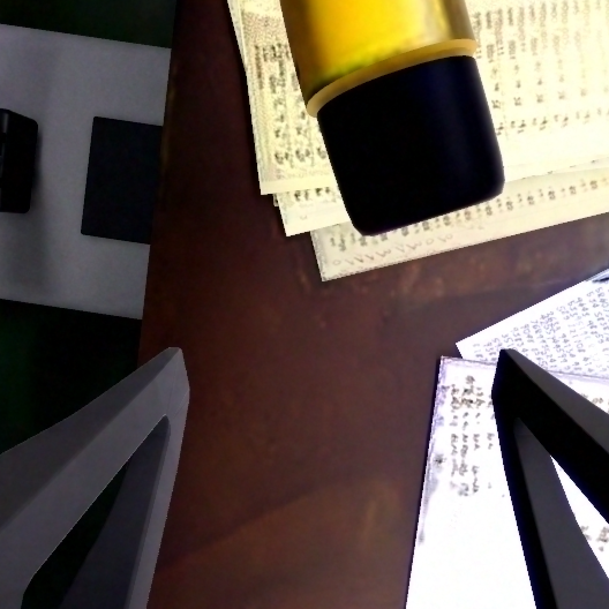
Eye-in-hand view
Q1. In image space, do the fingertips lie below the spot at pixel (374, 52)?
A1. yes

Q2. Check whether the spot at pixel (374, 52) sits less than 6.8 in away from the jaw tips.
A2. yes

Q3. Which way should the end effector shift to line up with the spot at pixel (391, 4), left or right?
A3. right

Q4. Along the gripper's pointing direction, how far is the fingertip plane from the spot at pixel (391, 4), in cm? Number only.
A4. 4.7

